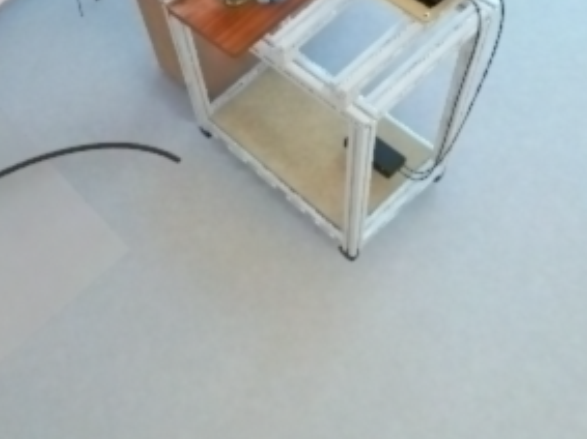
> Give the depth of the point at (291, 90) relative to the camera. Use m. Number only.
2.00
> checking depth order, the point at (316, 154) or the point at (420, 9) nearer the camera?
point at (420, 9)
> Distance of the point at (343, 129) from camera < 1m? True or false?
False.
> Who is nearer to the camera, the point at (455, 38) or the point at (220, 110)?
point at (455, 38)
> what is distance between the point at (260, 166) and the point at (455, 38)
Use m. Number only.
0.73
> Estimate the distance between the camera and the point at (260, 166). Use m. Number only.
1.90
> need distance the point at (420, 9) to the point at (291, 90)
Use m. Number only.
0.77
